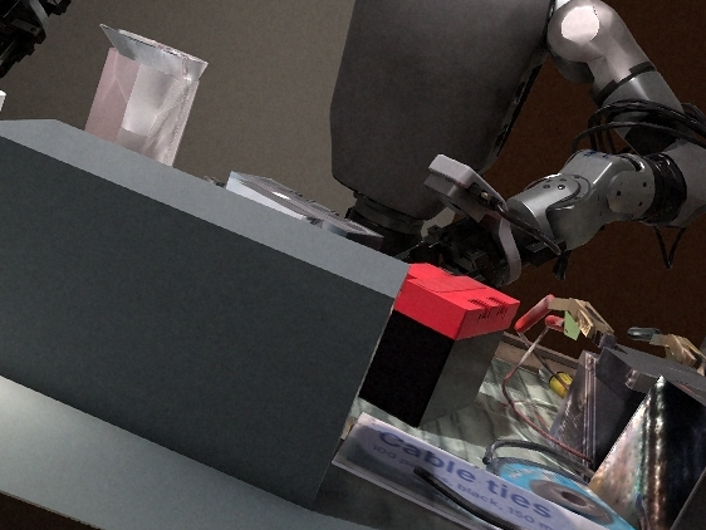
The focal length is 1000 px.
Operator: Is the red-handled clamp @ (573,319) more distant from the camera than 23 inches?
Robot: yes
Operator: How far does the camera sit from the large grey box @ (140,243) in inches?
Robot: around 18.3 inches
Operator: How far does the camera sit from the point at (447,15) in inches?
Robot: around 40.2 inches
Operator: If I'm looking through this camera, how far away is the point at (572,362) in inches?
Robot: around 39.8 inches
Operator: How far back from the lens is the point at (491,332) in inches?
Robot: around 27.4 inches
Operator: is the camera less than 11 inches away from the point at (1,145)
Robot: no
